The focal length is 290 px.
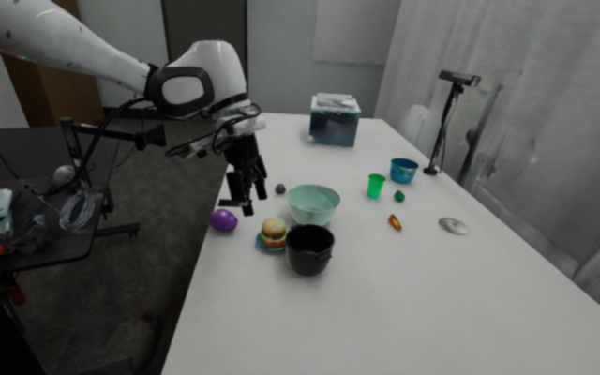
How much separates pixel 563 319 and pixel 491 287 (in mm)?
142

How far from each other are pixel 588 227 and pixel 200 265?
1.086 m

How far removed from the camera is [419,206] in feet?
3.411

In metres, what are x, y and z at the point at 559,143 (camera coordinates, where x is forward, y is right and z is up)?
(0.940, 0.831, 0.140)

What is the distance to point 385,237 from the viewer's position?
0.865 m

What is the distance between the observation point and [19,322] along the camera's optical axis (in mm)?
770

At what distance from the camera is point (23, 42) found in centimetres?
44.7

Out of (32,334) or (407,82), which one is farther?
(407,82)

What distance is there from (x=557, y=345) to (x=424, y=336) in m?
0.270

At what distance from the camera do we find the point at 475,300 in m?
0.678

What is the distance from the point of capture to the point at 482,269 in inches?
30.45

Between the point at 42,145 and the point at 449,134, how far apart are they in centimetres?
195.4

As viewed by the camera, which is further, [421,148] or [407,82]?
[407,82]

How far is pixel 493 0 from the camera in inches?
48.18

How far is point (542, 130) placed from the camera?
0.988m

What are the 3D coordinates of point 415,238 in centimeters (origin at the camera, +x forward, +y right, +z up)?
(87.2, 34.4, -15.2)

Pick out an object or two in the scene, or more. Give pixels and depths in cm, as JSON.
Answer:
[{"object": "green bowl", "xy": [322, 199], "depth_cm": 95.7}, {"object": "blue pot", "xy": [397, 173], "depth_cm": 116.9}, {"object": "black pot", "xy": [307, 256], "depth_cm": 65.9}, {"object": "dark teal box", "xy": [331, 134], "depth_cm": 148.6}, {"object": "green cup", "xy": [372, 192], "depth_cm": 105.1}]

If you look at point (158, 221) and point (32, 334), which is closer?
point (32, 334)
